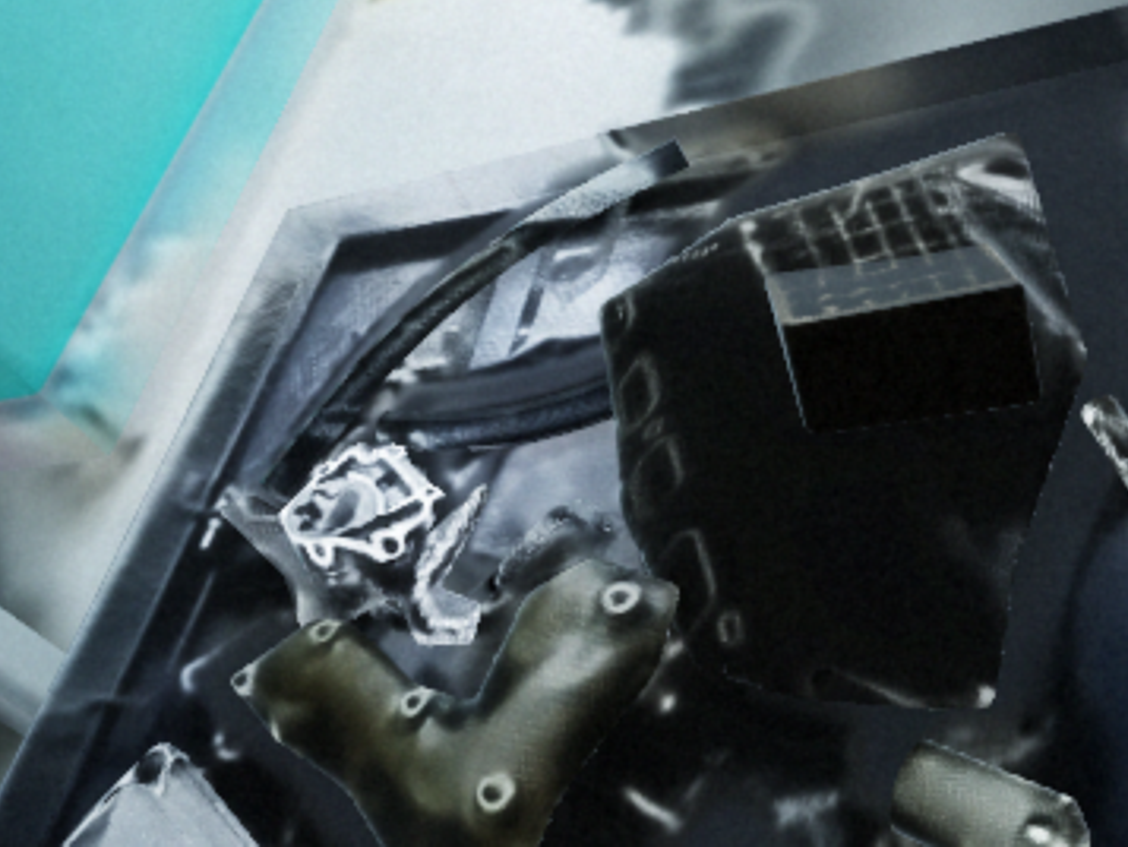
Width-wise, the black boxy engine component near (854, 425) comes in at 214 mm.
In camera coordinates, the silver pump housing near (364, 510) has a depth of 709 mm.
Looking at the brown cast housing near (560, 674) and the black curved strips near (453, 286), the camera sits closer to the brown cast housing.
